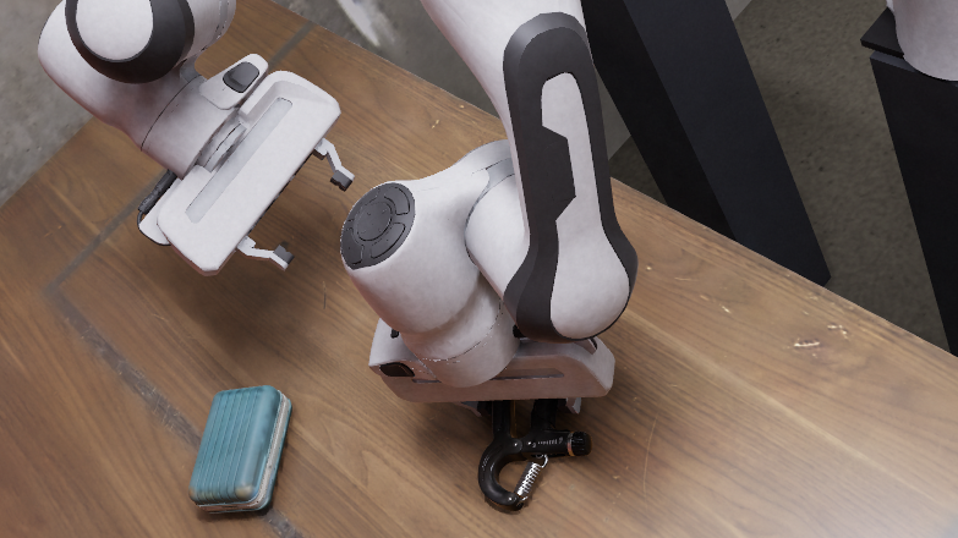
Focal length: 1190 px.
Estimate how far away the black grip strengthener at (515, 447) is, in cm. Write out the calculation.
Real size ≈ 8.9 cm
Edge pixels: (477, 478), (556, 414)
Size in pixels = √((556 - 477)² + (478 - 414)²) = 102 px
Depth = focal length × real size / size in pixels = 1190 × 8.9 / 102 = 103.8 cm
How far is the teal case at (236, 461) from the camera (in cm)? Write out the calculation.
Real size ≈ 12.2 cm
Edge pixels: (225, 512), (254, 386)
Size in pixels = √((254 - 225)² + (512 - 386)²) = 129 px
Depth = focal length × real size / size in pixels = 1190 × 12.2 / 129 = 112.5 cm
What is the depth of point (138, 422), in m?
1.288
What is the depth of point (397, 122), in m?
1.399
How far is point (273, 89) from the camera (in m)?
1.095
